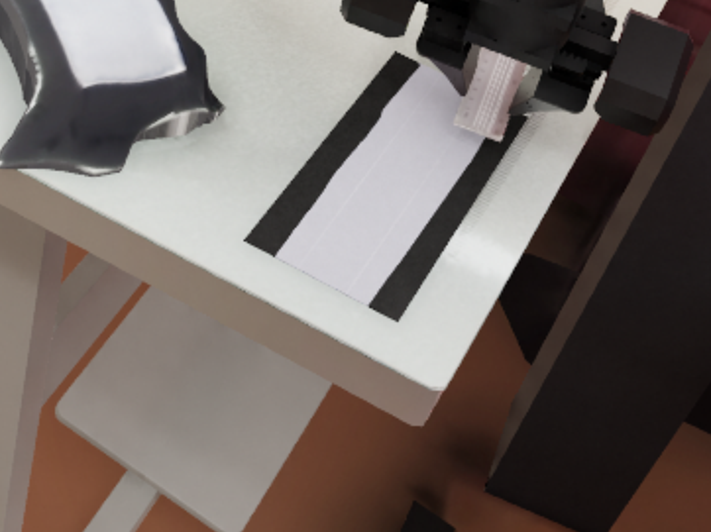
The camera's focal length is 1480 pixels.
I want to know how far the surface at (61, 6) is from the camera. Use m. ~0.81 m
For this image, determine the depth of the surface at (435, 118). Use m. ~0.89 m
Let me know the depth of the surface at (543, 293). Use m. ~1.83 m
